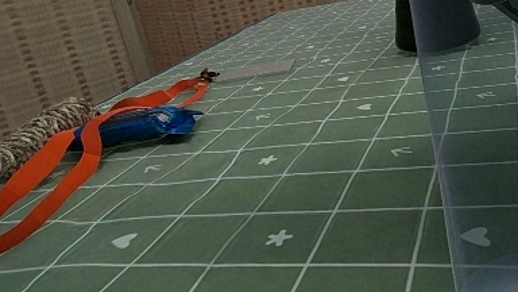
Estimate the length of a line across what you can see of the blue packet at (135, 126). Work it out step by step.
Actual size ≈ 8.9 cm
Opposite edges: (99, 134), (204, 113)
Apparent size = √((204 - 99)² + (134 - 113)²) = 107 px
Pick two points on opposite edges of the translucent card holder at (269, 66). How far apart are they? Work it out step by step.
Actual size ≈ 12.8 cm
Opposite edges: (190, 80), (296, 60)
Apparent size = √((296 - 190)² + (80 - 60)²) = 108 px
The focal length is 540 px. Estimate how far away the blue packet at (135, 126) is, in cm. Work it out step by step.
Depth = focal length · actual size / apparent size = 540 · 8.9 / 107 = 44.9 cm
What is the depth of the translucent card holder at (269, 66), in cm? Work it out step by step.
Depth = focal length · actual size / apparent size = 540 · 12.8 / 108 = 64.0 cm
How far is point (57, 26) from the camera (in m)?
0.77
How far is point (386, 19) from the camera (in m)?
0.84
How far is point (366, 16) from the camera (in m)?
0.91
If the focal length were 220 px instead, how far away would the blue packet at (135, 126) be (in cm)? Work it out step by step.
Depth = focal length · actual size / apparent size = 220 · 8.9 / 107 = 18.3 cm
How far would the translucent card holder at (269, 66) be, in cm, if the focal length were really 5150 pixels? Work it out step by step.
Depth = focal length · actual size / apparent size = 5150 · 12.8 / 108 = 610.4 cm
